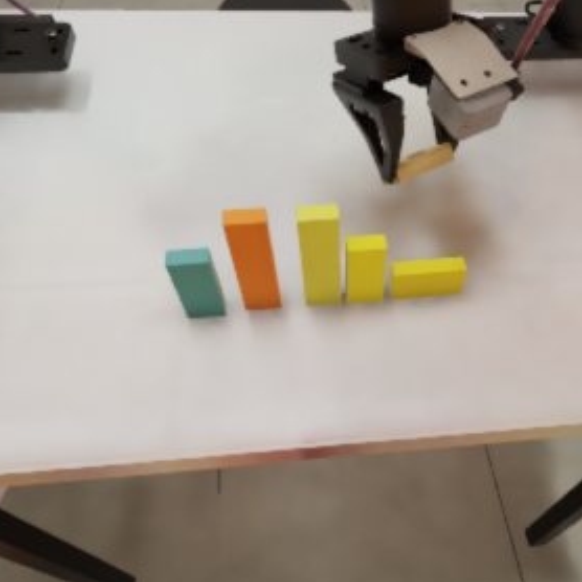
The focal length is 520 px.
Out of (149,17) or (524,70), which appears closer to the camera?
(524,70)

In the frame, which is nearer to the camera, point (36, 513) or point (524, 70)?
point (524, 70)

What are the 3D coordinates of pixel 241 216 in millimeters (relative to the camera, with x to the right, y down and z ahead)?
(-26, -43, 367)

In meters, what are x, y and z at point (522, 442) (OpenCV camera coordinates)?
(0.540, 0.350, 1.073)

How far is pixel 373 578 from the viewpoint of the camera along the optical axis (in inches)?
36.31

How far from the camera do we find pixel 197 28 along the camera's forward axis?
0.718 metres

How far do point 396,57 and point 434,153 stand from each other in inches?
4.04

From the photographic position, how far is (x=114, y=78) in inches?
25.79

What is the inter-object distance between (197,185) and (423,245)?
219mm

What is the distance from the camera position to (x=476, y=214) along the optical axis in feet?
1.583

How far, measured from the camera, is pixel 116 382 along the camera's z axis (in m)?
0.397

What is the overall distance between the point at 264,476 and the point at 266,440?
2.629 ft

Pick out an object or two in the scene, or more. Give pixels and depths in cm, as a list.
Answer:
- orange block (239, 227): 36.4 cm
- short yellow block (361, 289): 41.2 cm
- teal block (206, 294): 40.7 cm
- long yellow block (325, 243): 37.6 cm

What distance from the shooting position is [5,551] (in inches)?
26.34

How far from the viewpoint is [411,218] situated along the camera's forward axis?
48.5cm

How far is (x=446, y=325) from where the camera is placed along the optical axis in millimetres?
402

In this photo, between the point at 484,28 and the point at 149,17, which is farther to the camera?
the point at 149,17

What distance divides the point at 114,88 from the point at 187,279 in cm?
33.3
